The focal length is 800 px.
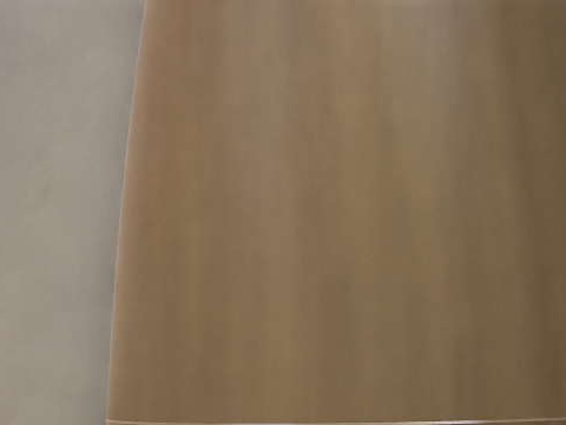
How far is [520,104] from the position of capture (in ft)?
0.283

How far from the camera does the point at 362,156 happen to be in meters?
0.081

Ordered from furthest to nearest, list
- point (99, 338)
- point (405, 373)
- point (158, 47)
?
point (99, 338) → point (158, 47) → point (405, 373)

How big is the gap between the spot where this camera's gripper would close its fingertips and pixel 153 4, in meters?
0.045

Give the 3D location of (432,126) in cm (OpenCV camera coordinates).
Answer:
(1.6, -0.9, 8.2)

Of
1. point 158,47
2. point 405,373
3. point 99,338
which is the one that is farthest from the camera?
point 99,338

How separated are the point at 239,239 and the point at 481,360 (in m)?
0.027

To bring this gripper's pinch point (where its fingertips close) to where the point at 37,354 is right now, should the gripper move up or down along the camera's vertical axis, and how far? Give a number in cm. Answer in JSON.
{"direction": "down", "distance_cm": 2.0}

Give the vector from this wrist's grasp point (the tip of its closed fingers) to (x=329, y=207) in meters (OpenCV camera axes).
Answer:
(-0.002, -0.007, -0.007)

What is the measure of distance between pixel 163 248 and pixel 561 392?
1.78 inches

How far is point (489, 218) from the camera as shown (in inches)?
3.19

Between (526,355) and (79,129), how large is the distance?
10.2 centimetres

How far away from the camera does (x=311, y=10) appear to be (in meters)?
0.087

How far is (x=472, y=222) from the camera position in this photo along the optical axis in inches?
3.16

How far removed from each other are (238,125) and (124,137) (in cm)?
7.0

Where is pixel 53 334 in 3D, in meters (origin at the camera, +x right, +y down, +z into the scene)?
(-0.042, 0.022, 0.148)

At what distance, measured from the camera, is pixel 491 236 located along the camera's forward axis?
80 mm

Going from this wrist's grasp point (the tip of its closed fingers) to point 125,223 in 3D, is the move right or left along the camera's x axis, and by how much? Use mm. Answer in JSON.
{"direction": "left", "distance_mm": 26}

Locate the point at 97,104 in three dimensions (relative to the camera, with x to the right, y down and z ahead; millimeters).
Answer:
(-35, -21, 153)

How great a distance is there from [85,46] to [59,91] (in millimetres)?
10

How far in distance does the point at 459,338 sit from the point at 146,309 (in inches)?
1.38

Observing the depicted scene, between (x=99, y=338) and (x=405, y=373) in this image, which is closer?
(x=405, y=373)

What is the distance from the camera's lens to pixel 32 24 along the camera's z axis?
15.6cm

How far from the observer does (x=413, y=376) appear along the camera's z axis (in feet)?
0.249

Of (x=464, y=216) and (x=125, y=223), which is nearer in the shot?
(x=464, y=216)

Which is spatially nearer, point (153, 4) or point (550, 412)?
point (550, 412)

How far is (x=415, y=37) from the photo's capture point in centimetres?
8.5
